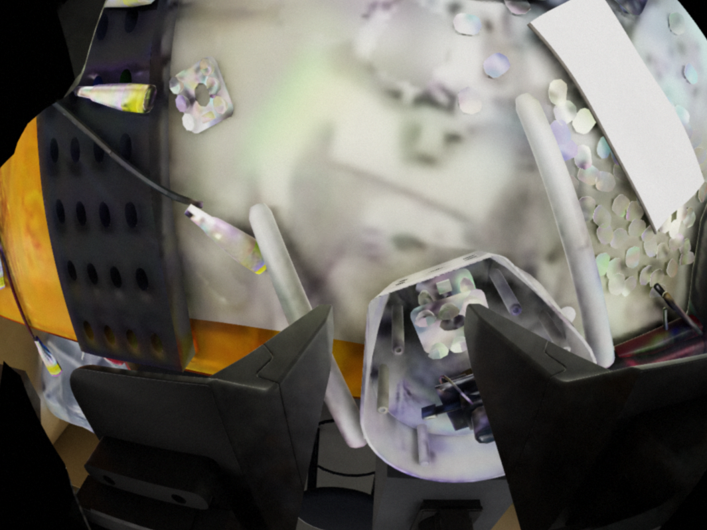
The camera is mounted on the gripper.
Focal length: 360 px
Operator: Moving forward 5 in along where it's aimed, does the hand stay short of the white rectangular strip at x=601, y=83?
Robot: nope
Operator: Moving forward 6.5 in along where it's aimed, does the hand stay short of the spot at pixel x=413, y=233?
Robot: nope
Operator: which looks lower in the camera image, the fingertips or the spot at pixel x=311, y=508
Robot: the spot at pixel x=311, y=508
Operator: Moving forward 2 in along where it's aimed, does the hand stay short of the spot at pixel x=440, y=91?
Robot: yep
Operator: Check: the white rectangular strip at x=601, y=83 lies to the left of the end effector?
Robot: nope
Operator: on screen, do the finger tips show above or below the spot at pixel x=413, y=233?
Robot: below
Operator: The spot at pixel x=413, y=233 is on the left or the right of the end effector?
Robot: right
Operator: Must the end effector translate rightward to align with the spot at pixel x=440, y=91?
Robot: yep
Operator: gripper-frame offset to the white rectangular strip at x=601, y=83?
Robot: 4.2 in right / 3.7 in up / 2.5 in forward
